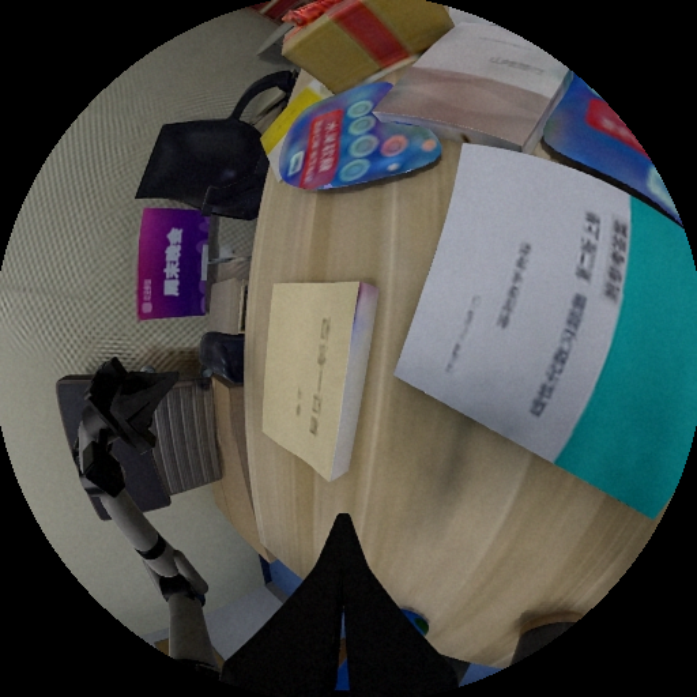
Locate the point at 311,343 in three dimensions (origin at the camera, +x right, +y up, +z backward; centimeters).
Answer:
(-3.7, 0.5, -24.1)

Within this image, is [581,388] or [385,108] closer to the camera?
[581,388]

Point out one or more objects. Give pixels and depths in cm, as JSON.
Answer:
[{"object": "beige book", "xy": [321, 398], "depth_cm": 22.9}]

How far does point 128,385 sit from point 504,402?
35.7 cm

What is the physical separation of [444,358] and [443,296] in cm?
4.3

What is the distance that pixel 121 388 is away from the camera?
0.599 feet

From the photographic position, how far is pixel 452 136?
0.148m

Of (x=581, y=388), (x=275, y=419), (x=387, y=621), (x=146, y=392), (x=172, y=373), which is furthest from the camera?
(x=275, y=419)

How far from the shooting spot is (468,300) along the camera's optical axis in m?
0.149

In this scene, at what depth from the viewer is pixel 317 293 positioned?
0.234 m

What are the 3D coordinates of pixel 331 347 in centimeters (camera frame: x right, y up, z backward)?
(-1.5, 0.1, -21.7)

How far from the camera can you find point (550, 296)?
11.5 cm

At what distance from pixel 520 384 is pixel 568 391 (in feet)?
0.114

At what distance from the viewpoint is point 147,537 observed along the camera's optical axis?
21.8 cm

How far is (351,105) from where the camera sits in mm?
202

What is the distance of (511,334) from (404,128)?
0.218m

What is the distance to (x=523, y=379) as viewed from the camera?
0.422 ft

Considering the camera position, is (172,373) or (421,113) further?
(172,373)
